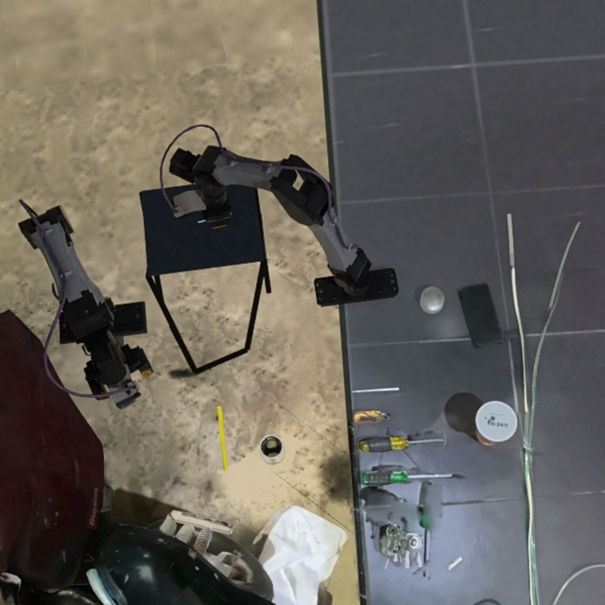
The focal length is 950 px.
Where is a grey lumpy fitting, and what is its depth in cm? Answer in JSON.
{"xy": [390, 544], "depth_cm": 206.3}
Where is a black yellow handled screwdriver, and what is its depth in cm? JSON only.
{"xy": [370, 444], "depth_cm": 214.3}
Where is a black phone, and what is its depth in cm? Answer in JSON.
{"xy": [479, 328], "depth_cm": 225.8}
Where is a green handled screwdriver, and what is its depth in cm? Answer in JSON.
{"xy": [375, 477], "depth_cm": 211.2}
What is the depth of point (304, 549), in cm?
220.2
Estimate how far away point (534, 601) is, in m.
2.03
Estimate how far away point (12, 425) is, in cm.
185.7
